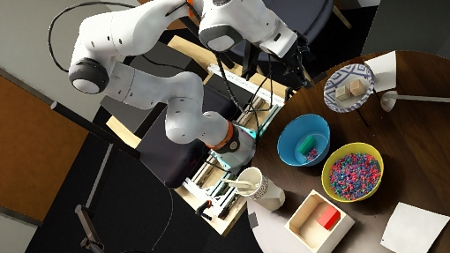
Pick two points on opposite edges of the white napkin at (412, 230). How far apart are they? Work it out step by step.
Real span ≈ 12.5 cm
Edge pixels: (388, 221), (435, 239)
Apparent span = sqrt((435 - 388)^2 + (239 - 221)^2) = 50 px
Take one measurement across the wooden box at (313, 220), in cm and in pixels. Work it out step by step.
Real span ≈ 14.3 cm
Edge pixels: (298, 208), (339, 240)
Apparent span = sqrt((339 - 298)^2 + (240 - 208)^2) = 52 px
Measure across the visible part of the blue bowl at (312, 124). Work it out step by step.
Real span ≈ 15.8 cm
Edge pixels: (303, 114), (303, 165)
Apparent span = 165 - 114 = 51 px
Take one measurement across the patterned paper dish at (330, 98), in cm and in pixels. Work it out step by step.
Real span ≈ 15.5 cm
Edge pixels: (324, 102), (373, 74)
Apparent span = sqrt((373 - 324)^2 + (102 - 74)^2) = 56 px
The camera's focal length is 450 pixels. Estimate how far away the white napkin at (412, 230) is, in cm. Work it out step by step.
Distance from the camera = focal length * real span / apparent span = 450 * 12.5 / 50 = 112.5 cm
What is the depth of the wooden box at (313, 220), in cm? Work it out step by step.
Distance from the camera = focal length * real span / apparent span = 450 * 14.3 / 52 = 123.8 cm
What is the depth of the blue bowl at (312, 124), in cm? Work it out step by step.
Distance from the camera = focal length * real span / apparent span = 450 * 15.8 / 51 = 139.4 cm
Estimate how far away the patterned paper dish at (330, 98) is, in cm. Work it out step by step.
Distance from the camera = focal length * real span / apparent span = 450 * 15.5 / 56 = 124.6 cm
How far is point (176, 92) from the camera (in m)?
1.417
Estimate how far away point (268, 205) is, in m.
1.340
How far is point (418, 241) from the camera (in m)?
1.090
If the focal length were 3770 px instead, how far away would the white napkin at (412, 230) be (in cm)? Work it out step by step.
Distance from the camera = focal length * real span / apparent span = 3770 * 12.5 / 50 = 942.5 cm
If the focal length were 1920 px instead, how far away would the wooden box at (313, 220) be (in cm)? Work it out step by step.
Distance from the camera = focal length * real span / apparent span = 1920 * 14.3 / 52 = 528.0 cm
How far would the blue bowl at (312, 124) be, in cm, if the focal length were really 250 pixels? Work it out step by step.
Distance from the camera = focal length * real span / apparent span = 250 * 15.8 / 51 = 77.5 cm
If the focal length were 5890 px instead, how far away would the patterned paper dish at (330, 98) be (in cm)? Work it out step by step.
Distance from the camera = focal length * real span / apparent span = 5890 * 15.5 / 56 = 1630.3 cm
